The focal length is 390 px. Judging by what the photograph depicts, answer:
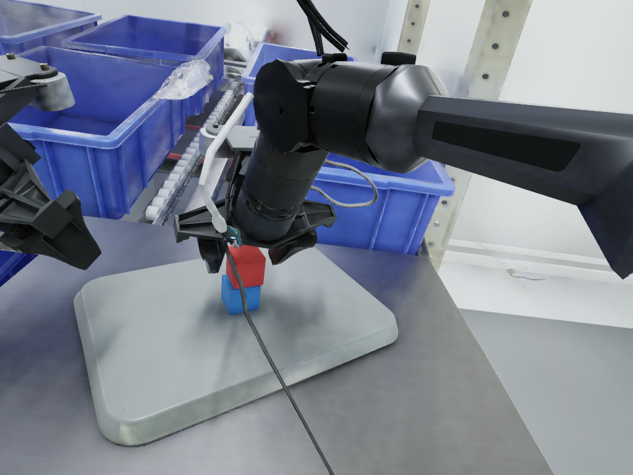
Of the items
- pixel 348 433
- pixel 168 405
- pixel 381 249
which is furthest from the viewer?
pixel 381 249

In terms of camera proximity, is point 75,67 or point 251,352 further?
point 75,67

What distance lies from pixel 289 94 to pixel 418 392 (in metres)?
0.35

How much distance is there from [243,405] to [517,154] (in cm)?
33.7

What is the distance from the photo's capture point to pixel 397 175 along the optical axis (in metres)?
0.95

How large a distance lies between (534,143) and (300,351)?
0.34 metres

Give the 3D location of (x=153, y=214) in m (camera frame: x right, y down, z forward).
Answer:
(-0.317, -0.044, 0.763)

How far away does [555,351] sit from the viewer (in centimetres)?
181.3

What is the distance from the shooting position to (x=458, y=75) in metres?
1.97

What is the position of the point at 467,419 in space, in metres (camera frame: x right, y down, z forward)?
(0.157, 0.189, 0.409)

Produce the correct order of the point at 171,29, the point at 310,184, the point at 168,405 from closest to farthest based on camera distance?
1. the point at 310,184
2. the point at 168,405
3. the point at 171,29

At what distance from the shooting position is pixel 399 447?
36.8cm

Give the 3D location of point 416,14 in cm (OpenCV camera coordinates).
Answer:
(31.7, -70.9, 124.7)

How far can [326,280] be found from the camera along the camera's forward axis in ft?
1.84

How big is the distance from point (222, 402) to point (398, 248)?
46.2 cm

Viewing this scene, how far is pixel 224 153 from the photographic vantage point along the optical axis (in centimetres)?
38.7

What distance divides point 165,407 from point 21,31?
1.63 meters

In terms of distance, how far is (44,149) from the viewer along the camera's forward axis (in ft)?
2.03

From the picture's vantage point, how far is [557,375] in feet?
5.49

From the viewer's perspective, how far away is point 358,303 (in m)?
0.52

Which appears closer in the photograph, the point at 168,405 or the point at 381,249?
the point at 168,405

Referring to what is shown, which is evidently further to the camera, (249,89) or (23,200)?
(249,89)

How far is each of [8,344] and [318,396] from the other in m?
0.33
